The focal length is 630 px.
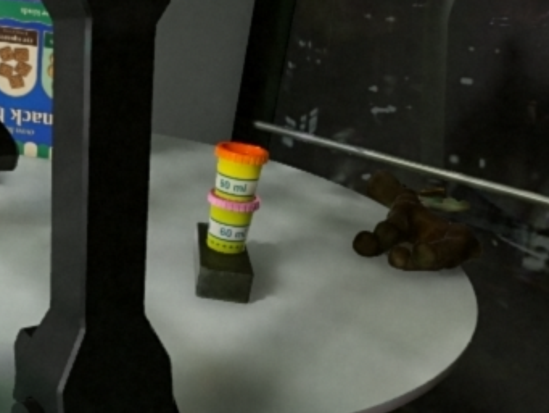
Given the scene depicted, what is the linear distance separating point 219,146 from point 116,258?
1.031ft

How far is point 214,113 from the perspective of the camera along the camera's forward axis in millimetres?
2174

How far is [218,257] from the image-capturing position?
0.604m

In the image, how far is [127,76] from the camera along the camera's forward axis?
28.5 cm

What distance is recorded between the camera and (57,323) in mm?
304

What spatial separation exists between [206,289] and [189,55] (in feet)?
4.905

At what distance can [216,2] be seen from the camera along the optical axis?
1996 mm

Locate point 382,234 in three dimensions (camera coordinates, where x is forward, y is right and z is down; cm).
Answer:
(76.2, 11.7, 3.2)

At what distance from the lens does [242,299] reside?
588 millimetres

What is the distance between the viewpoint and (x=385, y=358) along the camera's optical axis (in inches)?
21.76

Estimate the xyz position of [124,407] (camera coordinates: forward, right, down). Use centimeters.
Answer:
(30.9, -7.5, 10.1)

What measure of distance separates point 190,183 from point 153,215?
0.175m

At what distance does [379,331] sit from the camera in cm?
59.9

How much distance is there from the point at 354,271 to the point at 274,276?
10.5 cm
